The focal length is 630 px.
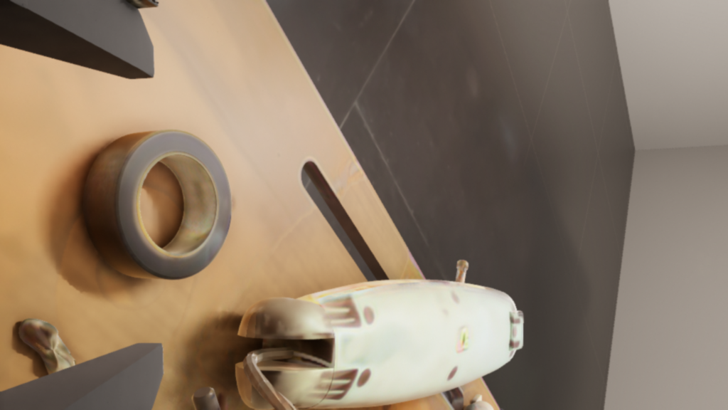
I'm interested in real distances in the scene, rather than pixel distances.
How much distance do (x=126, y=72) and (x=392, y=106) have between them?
1.317 meters

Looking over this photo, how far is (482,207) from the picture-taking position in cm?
196.0

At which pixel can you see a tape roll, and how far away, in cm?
(126, 233), 21.4 cm

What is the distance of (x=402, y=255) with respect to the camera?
42.5cm

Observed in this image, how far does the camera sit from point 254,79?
0.983 ft

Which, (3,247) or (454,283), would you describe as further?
(454,283)

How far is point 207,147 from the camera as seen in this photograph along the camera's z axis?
0.246m

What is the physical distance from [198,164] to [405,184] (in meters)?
1.289

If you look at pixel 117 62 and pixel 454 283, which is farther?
pixel 454 283

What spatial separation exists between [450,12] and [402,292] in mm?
1564

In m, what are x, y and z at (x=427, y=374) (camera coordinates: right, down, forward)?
(0.036, 0.096, 0.356)

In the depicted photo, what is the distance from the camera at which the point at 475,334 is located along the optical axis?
1.374ft

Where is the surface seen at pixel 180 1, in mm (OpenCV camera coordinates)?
(-76, -85, 261)

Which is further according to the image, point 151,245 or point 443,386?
point 443,386

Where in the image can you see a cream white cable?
[273,393]

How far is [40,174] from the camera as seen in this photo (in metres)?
0.208

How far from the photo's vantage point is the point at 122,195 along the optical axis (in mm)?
213

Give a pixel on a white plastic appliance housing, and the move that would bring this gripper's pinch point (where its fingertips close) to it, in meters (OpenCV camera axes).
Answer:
(401, 355), offset (0.080, 0.076, 0.125)

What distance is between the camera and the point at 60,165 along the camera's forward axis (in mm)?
214

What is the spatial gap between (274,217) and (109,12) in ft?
0.552

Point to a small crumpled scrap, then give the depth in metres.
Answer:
(51,353), 0.205 metres
